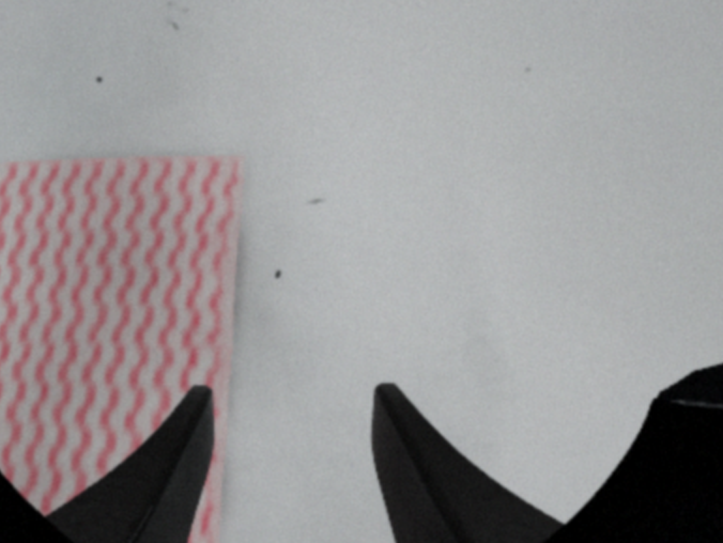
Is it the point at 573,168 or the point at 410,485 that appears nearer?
the point at 410,485

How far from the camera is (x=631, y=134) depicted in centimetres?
27.6

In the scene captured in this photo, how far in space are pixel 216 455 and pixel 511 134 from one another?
253mm

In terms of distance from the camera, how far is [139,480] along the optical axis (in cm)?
7.8

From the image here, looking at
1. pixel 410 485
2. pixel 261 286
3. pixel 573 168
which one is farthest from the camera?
pixel 573 168

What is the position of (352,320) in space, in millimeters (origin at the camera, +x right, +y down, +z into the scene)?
(-9, 28, 246)

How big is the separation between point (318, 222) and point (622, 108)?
7.49 inches

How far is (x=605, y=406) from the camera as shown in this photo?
24.4cm

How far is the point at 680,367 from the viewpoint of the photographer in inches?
9.86

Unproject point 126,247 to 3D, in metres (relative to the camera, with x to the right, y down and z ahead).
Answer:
(-0.150, -0.015, 0.246)

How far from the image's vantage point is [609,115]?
0.913 ft

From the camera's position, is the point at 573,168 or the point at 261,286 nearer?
the point at 261,286

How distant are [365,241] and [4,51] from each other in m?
0.304

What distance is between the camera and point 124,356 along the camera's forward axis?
0.763 feet

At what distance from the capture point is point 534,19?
0.952 feet

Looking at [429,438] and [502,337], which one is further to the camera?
[502,337]

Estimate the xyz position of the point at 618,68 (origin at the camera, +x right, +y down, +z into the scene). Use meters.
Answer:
(0.148, -0.122, 0.285)

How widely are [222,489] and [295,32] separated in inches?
11.36

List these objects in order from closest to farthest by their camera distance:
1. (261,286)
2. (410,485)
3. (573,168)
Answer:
(410,485) → (261,286) → (573,168)

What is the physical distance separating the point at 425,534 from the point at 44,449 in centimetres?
24.3

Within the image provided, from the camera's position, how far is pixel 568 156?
27.2 cm

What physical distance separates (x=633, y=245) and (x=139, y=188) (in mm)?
291

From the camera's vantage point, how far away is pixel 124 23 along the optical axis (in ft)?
0.921
